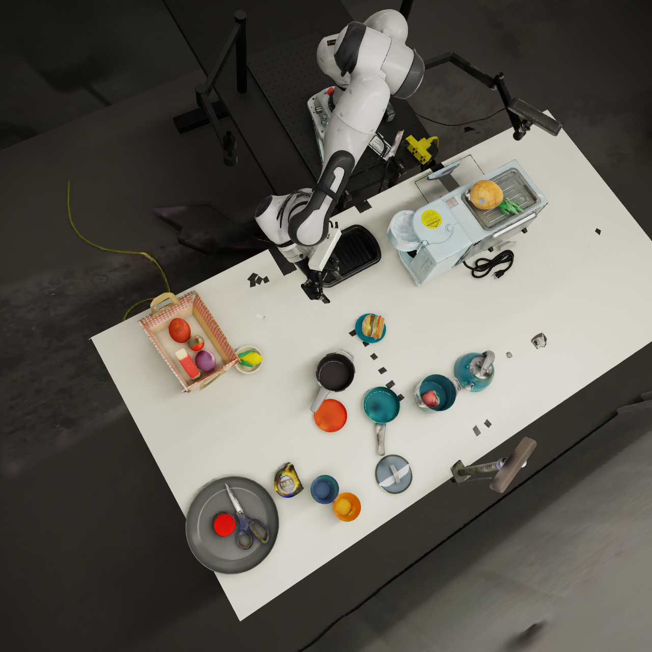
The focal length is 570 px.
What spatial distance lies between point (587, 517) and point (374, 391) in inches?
27.53

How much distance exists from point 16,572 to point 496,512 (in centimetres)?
185.9

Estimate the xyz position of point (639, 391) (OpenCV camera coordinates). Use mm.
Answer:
(1479, 312, 2705)

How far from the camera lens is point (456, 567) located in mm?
1919

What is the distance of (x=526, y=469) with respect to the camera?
2.526m

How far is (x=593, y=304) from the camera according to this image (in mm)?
1947

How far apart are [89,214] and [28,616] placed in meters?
1.678

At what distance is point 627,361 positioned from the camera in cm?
274.5

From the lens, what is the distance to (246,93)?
2.002 metres

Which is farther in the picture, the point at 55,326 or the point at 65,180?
the point at 65,180

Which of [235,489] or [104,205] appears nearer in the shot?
[235,489]

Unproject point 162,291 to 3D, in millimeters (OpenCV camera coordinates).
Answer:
(-737, -157, 2575)

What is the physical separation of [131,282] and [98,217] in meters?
0.362

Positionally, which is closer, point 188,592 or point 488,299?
point 488,299

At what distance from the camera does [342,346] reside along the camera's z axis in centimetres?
179.4

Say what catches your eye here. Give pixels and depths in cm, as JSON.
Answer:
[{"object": "teal shallow pan", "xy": [375, 404], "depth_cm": 174.8}, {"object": "tape measure", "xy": [282, 486], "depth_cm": 160.0}, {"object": "toy hamburger", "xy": [374, 330], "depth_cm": 175.3}, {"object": "orange plush pineapple", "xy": [485, 199], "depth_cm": 171.8}, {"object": "scissors", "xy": [246, 522], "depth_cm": 158.7}, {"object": "light blue breakfast maker", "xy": [447, 233], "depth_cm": 172.4}]

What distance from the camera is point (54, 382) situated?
2.398 meters

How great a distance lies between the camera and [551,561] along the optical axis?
1491 mm
